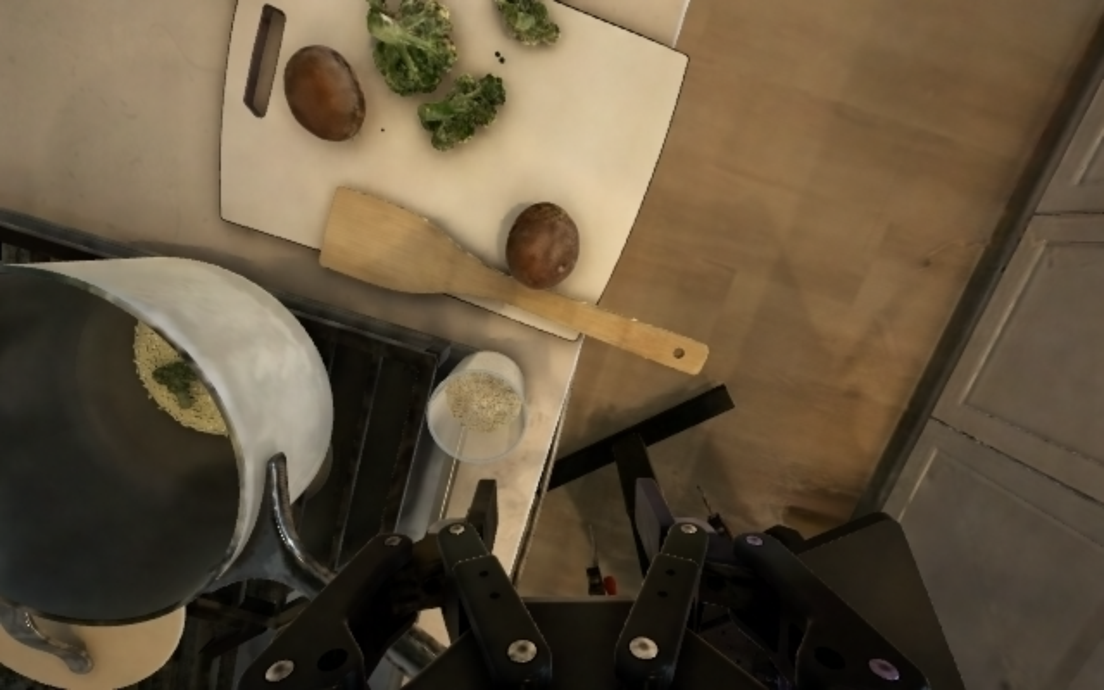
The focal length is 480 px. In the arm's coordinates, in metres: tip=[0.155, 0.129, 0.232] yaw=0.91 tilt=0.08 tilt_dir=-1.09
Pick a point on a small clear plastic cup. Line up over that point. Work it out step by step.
Small clear plastic cup: pixel (478, 445)
Going straight down, the gripper lands at: (567, 369)
Error right in the picture ≈ -0.066 m
Error up in the picture ≈ -0.046 m
Picture right, in the arm's axes = (cos(yaw), sin(yaw)) = (cos(0.91), sin(0.91)) = (0.614, 0.790)
Picture up, in the arm's axes = (-sin(yaw), cos(yaw)) = (-0.790, 0.614)
Move = error right × picture right + error up × picture up = -0.066 × (0.614, 0.790) + (-0.046) × (-0.790, 0.614) = (-0.004, -0.080) m
Target = tip + move = (0.155, 0.129) + (-0.004, -0.080) = (0.151, 0.049) m
Distance to move = √((-0.004)² + (-0.080)²) = 0.080 m
Lined up already (within 0.02 m)? 0.080 ≥ 0.02, so no
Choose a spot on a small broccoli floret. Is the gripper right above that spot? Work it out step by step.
Small broccoli floret: pixel (525, 23)
Going straight down, the gripper lands at: (567, 369)
Error right in the picture ≈ -0.029 m
Error up in the picture ≈ 0.238 m
Picture right, in the arm's axes = (cos(yaw), sin(yaw)) = (cos(0.91), sin(0.91)) = (0.614, 0.790)
Picture up, in the arm's axes = (-sin(yaw), cos(yaw)) = (-0.790, 0.614)
Move = error right × picture right + error up × picture up = -0.029 × (0.614, 0.790) + 0.238 × (-0.790, 0.614) = (-0.206, 0.123) m
Target = tip + move = (0.155, 0.129) + (-0.206, 0.123) = (-0.051, 0.252) m
Distance to move = √((-0.206)² + 0.123²) = 0.240 m
Lined up (within 0.02 m)? 0.240 ≥ 0.02, so no
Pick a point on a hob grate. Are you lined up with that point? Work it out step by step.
Hob grate: pixel (382, 345)
Going straight down, the gripper lands at: (567, 369)
Error right in the picture ≈ -0.132 m
Error up in the picture ≈ 0.029 m
Picture right, in the arm's axes = (cos(yaw), sin(yaw)) = (cos(0.91), sin(0.91)) = (0.614, 0.790)
Picture up, in the arm's axes = (-sin(yaw), cos(yaw)) = (-0.790, 0.614)
Move = error right × picture right + error up × picture up = -0.132 × (0.614, 0.790) + 0.029 × (-0.790, 0.614) = (-0.104, -0.086) m
Target = tip + move = (0.155, 0.129) + (-0.104, -0.086) = (0.051, 0.043) m
Distance to move = √((-0.104)² + (-0.086)²) = 0.135 m
Lined up (within 0.02 m)? 0.135 ≥ 0.02, so no
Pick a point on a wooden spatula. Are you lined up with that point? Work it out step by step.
Wooden spatula: pixel (407, 252)
Going straight down, the gripper lands at: (567, 369)
Error right in the picture ≈ -0.118 m
Error up in the picture ≈ 0.093 m
Picture right, in the arm's axes = (cos(yaw), sin(yaw)) = (cos(0.91), sin(0.91)) = (0.614, 0.790)
Picture up, in the arm's axes = (-sin(yaw), cos(yaw)) = (-0.790, 0.614)
Move = error right × picture right + error up × picture up = -0.118 × (0.614, 0.790) + 0.093 × (-0.790, 0.614) = (-0.146, -0.036) m
Target = tip + move = (0.155, 0.129) + (-0.146, -0.036) = (0.009, 0.093) m
Distance to move = √((-0.146)² + (-0.036)²) = 0.150 m
Lined up (within 0.02 m)? 0.150 ≥ 0.02, so no
